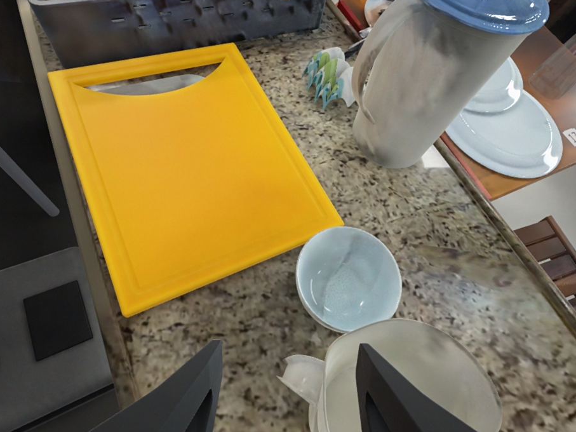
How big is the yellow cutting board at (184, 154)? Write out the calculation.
Real size ≈ 29.9 cm
Edge pixels: (85, 196), (278, 115)
Apparent size = √((278 - 85)² + (196 - 115)²) = 209 px
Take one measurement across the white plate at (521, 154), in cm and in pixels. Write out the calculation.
Real size ≈ 15.8 cm
Edge pixels: (486, 112), (547, 173)
Apparent size = √((547 - 486)² + (173 - 112)²) = 86 px
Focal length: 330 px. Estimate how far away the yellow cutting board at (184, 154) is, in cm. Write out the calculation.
Distance from the camera = focal length · real size / apparent size = 330 · 29.9 / 209 = 47.2 cm
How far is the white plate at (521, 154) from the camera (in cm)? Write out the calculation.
Distance from the camera = focal length · real size / apparent size = 330 · 15.8 / 86 = 60.6 cm
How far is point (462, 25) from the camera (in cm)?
33.4
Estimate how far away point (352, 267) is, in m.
0.447
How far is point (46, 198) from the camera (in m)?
1.255
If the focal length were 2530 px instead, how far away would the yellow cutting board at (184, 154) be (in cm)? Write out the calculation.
Distance from the camera = focal length · real size / apparent size = 2530 · 29.9 / 209 = 361.9 cm
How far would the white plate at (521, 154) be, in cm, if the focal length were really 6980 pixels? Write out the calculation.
Distance from the camera = focal length · real size / apparent size = 6980 · 15.8 / 86 = 1282.4 cm
